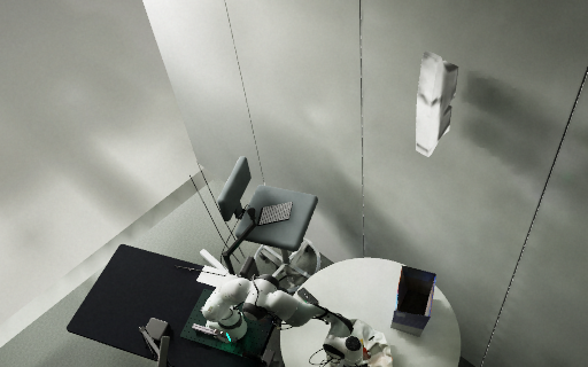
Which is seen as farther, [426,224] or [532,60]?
[426,224]

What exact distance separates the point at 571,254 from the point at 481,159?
0.565m

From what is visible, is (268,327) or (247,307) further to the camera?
(268,327)

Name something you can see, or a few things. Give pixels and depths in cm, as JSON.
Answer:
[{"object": "blue snack box", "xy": [415, 299], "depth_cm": 304.1}, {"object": "flat rectangular slab", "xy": [271, 216], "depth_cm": 375.0}]

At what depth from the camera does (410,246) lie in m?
3.494

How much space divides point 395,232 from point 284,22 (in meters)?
1.416

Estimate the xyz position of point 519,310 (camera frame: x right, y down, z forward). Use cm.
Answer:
(120.6, 67.8, 308.7)

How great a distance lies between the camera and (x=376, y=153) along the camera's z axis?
10.310 ft

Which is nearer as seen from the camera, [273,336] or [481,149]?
[481,149]

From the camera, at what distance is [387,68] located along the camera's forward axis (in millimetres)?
2649

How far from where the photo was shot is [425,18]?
2304mm

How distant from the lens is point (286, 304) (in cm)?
249.4

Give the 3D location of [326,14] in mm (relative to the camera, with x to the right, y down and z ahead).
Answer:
(154, -798, 2721)

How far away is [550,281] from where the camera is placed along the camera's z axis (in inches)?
108.47

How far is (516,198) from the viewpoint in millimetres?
2573

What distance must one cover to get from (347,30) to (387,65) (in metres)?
0.255

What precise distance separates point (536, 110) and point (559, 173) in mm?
296

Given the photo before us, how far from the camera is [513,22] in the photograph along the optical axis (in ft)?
6.644
